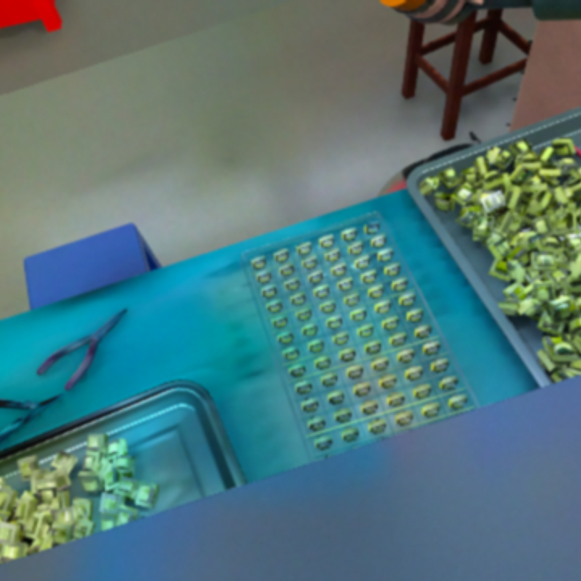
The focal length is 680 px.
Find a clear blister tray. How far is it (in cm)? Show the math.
Pixel: (413, 405)
Edge pixels: (271, 360), (429, 306)
Size in the image = sqrt((429 - 271)^2 + (360 - 306)^2) = 167 px
Real size ≈ 19.9 cm
Distance = focal length * real size / size in the image = 680 * 19.9 / 167 = 81.0 cm
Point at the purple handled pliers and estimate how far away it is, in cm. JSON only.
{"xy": [96, 338], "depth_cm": 88.2}
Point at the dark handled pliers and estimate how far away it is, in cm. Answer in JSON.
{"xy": [5, 431], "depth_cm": 83.1}
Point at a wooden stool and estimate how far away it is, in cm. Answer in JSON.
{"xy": [462, 31], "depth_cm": 161.3}
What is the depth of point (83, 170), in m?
2.08
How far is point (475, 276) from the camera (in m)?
0.82
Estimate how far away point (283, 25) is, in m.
2.29
